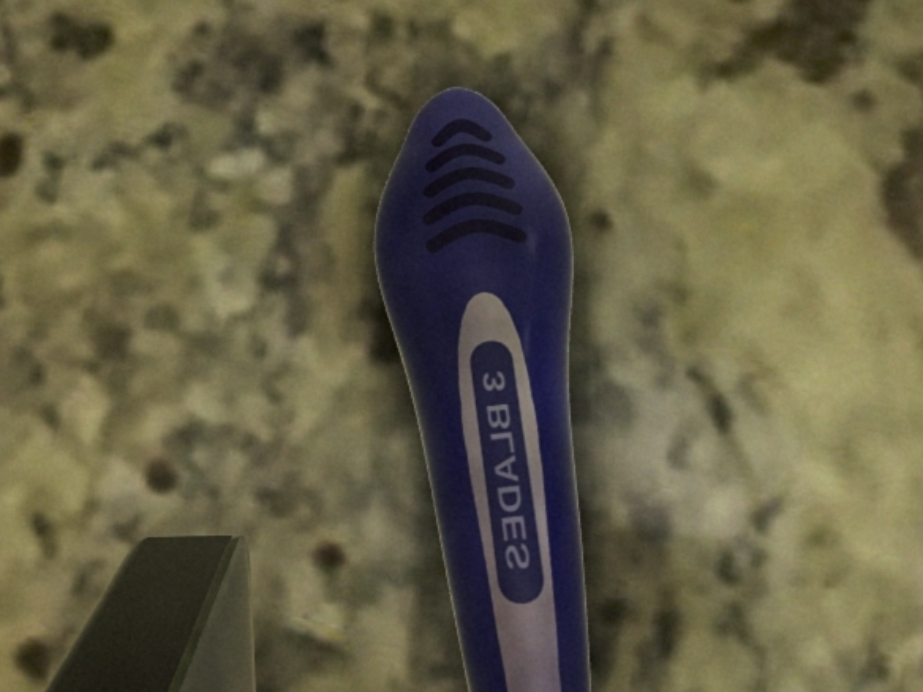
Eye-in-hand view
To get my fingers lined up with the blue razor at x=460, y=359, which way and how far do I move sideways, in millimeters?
12 mm left
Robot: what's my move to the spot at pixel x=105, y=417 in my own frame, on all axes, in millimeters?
51 mm left, 0 mm up, 57 mm forward
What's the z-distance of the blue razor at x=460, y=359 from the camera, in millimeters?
118 mm
